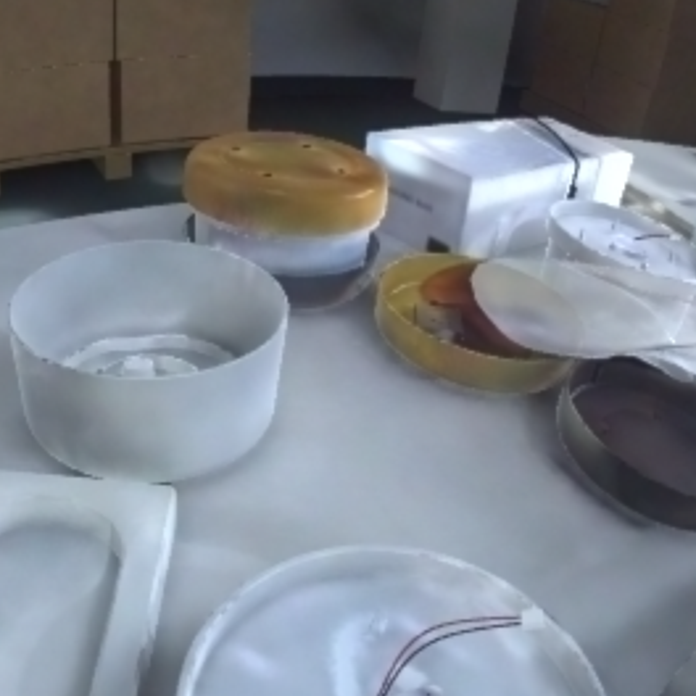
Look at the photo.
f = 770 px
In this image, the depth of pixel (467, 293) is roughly 71 cm.
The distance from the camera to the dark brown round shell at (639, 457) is 54 cm.
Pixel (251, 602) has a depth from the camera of 30 cm.
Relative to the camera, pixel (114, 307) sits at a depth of 55 cm.
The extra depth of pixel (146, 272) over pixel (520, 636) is 24 cm.
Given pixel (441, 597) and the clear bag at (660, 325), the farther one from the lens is the clear bag at (660, 325).
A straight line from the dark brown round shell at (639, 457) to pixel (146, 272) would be 38 cm long.
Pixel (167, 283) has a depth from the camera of 55 cm.
